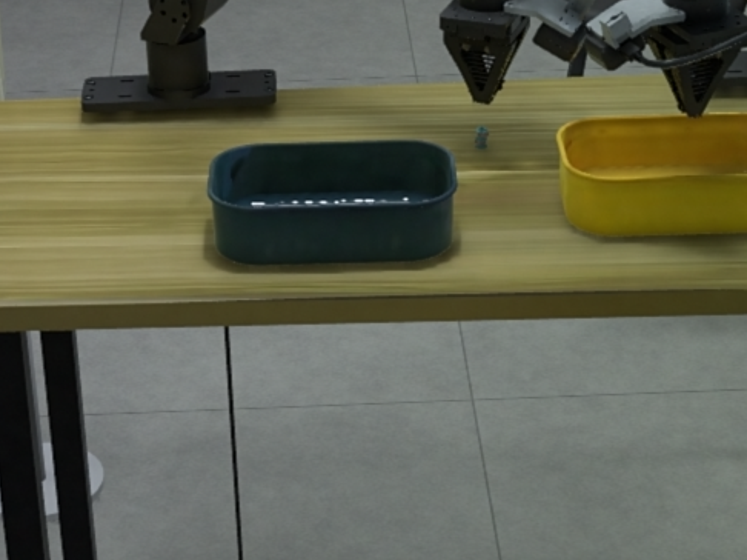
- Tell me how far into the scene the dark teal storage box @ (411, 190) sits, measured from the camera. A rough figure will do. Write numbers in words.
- one hundred ninety-seven centimetres
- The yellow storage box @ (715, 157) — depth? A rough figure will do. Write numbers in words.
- one hundred ninety-nine centimetres
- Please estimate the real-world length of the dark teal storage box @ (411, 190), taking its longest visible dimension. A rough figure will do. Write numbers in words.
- twenty-one centimetres
